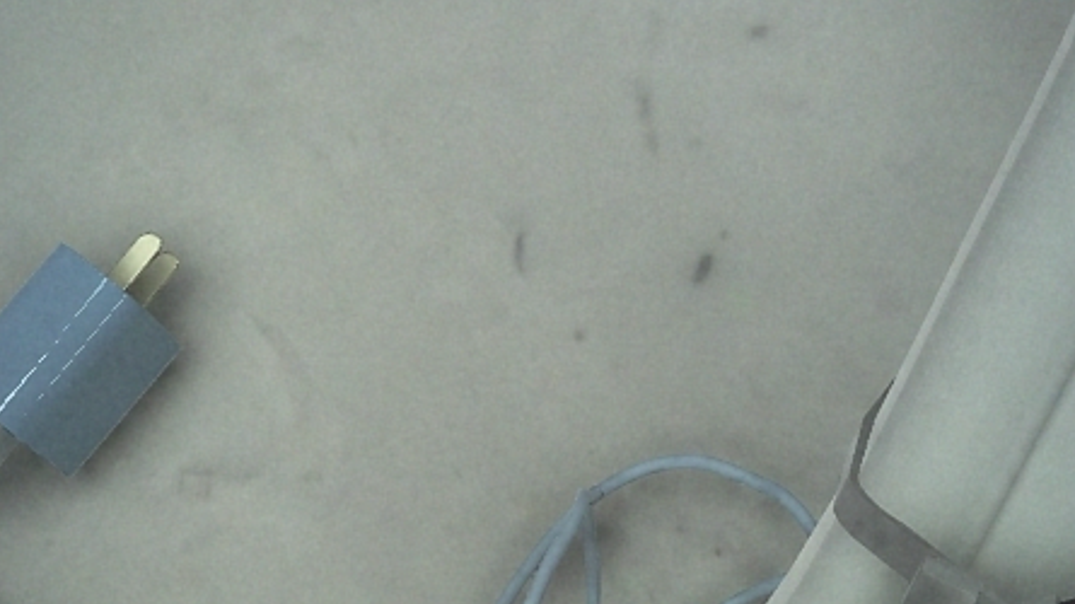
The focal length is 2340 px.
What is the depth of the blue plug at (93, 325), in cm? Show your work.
Real size ≈ 5.8 cm
Endpoints: (5, 429), (161, 247)
Size in the image = √((161 - 5)² + (429 - 247)²) = 240 px
Distance from the camera = focal length × real size / size in the image = 2340 × 5.8 / 240 = 56.5 cm
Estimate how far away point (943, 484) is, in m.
0.223
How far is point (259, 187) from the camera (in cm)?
59.5
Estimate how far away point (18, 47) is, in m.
0.607
